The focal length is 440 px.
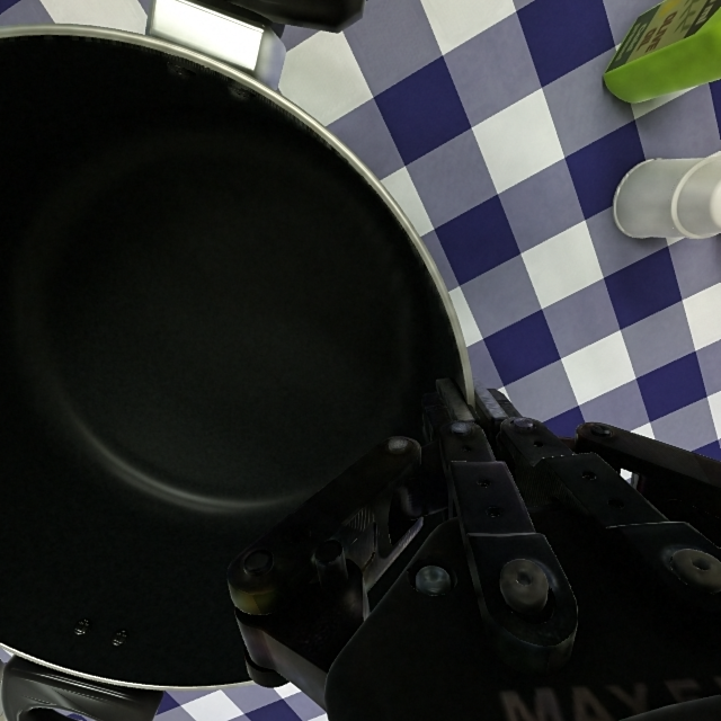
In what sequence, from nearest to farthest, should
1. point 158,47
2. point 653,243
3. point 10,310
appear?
1. point 158,47
2. point 10,310
3. point 653,243

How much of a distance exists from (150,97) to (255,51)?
8.6 cm

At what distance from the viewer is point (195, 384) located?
25.8 cm

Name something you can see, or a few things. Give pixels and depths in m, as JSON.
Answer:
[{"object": "white container", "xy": [640, 196], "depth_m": 0.250}]

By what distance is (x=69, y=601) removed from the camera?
21.5cm

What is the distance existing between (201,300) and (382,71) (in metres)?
0.160

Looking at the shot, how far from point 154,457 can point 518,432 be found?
9.36 inches

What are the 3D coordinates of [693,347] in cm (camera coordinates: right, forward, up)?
(23.3, 31.0, 0.9)

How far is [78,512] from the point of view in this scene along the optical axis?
24.9cm

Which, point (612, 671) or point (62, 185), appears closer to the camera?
point (612, 671)

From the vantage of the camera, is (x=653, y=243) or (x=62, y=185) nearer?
(x=62, y=185)

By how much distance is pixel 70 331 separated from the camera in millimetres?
250

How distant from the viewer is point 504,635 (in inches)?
2.39

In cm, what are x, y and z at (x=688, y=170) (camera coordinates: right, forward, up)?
(16.5, 22.2, 9.5)

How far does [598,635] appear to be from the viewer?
6.5 centimetres

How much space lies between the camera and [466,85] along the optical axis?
0.248 metres

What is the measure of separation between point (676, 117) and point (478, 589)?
30.8cm

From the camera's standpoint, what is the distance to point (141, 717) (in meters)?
0.209
